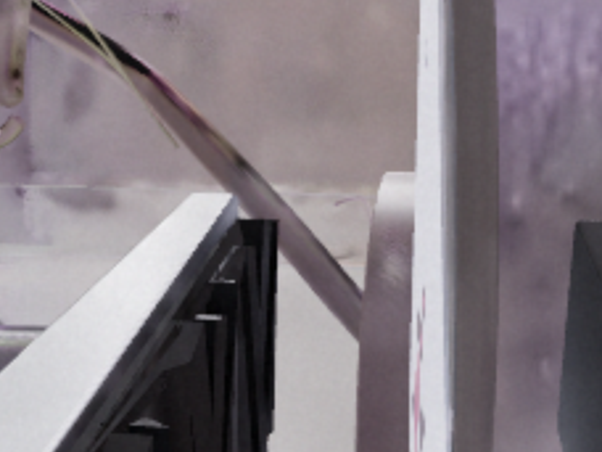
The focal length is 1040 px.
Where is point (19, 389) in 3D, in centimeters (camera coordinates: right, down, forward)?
(-1.3, 0.8, 5.2)

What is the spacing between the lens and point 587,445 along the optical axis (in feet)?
0.231

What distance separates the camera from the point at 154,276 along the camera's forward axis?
0.067 m

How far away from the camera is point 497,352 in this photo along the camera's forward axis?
128 millimetres

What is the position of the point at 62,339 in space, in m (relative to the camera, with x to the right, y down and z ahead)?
(-0.013, 0.006, 0.058)

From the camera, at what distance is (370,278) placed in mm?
407

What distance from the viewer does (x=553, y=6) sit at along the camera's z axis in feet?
0.389

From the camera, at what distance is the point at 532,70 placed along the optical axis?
11.9cm

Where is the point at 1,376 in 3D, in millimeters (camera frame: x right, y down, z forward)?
(-15, 7, 53)

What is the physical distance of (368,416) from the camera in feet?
1.283

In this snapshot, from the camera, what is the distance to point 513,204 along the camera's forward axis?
0.122 m

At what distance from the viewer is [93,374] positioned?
53mm
